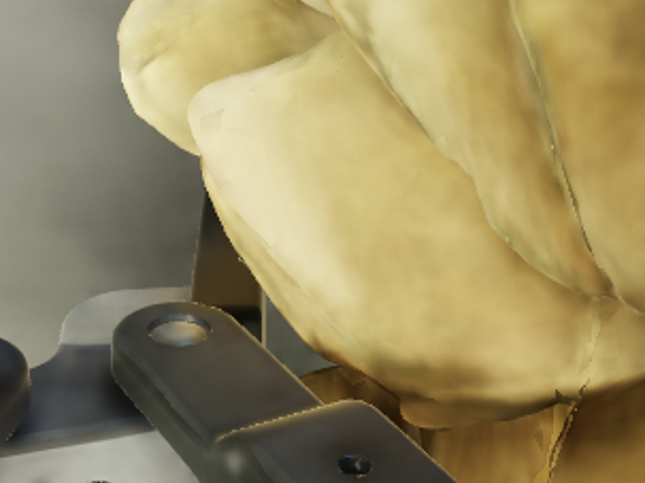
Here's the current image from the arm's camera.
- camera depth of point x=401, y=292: 11.6 centimeters
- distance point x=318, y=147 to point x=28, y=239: 8.6 centimeters
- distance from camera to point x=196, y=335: 12.2 centimeters
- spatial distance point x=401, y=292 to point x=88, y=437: 2.9 centimeters
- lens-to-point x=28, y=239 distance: 19.6 centimeters
